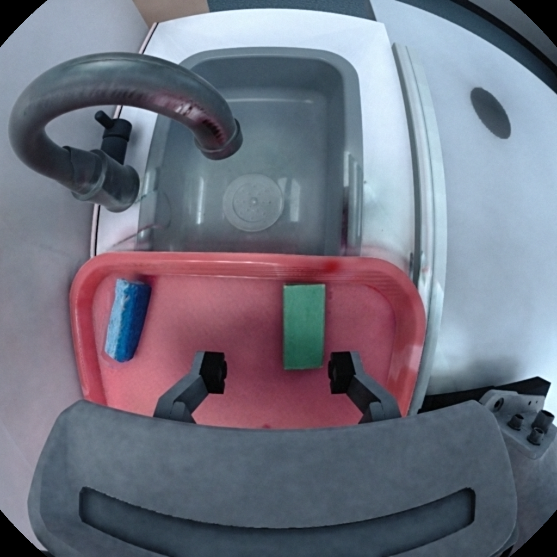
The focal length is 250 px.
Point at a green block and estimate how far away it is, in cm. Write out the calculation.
Position in the image: (304, 335)
Endpoints: (282, 326), (324, 326)
Span in the image = 324 - 282 = 42 px
Actual span ≈ 2.9 cm
Distance = focal length * actual span / span in the image = 250 * 2.9 / 42 = 17.3 cm
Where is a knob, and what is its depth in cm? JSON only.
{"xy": [113, 127], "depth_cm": 14.5}
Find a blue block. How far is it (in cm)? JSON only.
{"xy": [130, 333], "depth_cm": 16.6}
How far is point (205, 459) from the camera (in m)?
0.068
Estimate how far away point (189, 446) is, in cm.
7.1
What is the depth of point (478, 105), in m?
0.188
